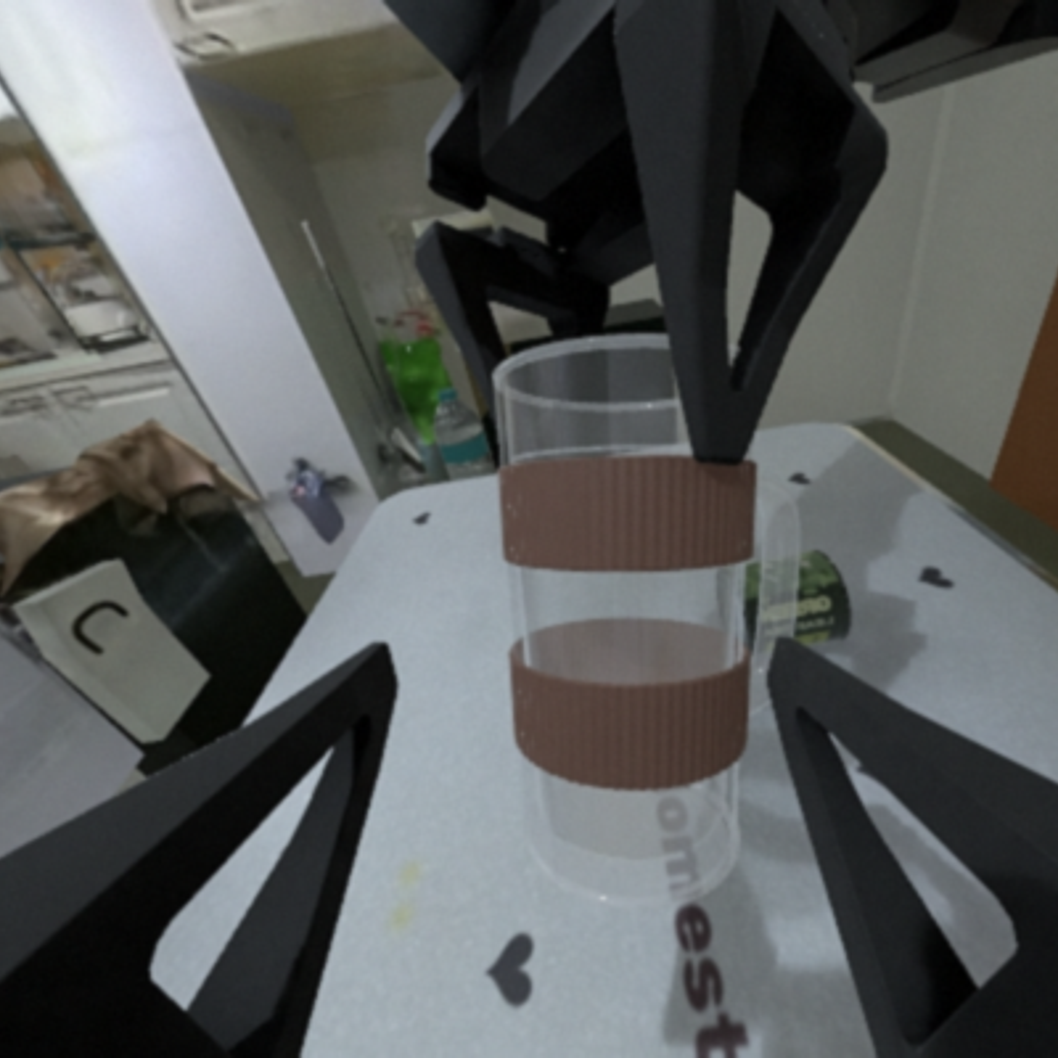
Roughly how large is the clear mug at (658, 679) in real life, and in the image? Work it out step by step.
True size ~ 12.7 cm
Opposite edges: (638, 333), (672, 903)
Size in the image = sqrt((672 - 638)**2 + (903 - 333)**2) = 571 px
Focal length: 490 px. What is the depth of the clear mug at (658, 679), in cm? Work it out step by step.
Distance from the camera = focal length * true size / size in the image = 490 * 12.7 / 571 = 10.9 cm
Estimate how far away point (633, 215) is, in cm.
14.7
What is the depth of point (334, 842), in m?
0.085
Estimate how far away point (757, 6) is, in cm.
7.6
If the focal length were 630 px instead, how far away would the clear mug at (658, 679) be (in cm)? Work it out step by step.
Distance from the camera = focal length * true size / size in the image = 630 * 12.7 / 571 = 14.0 cm
